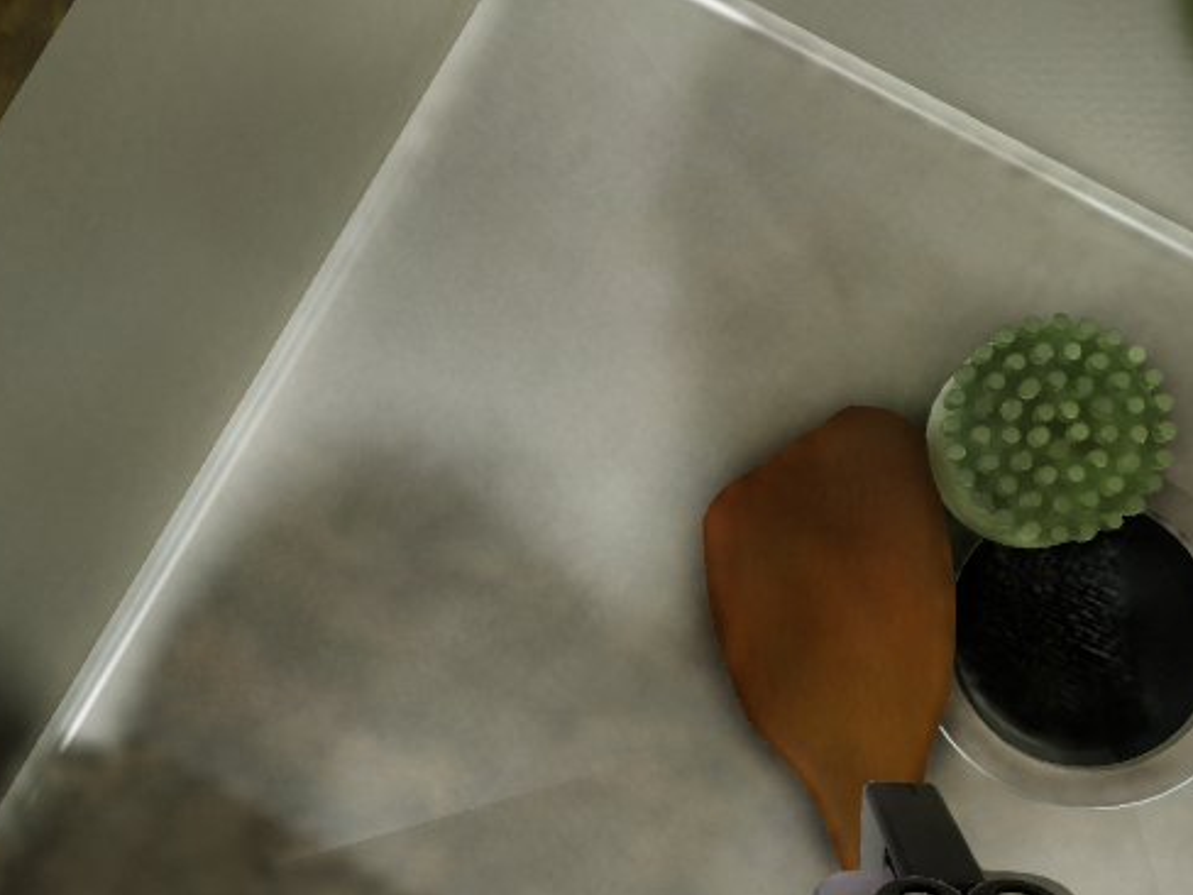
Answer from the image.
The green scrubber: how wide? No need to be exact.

0.07 m.

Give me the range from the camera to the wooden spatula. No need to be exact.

0.30 m.

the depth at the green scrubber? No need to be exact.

0.29 m.

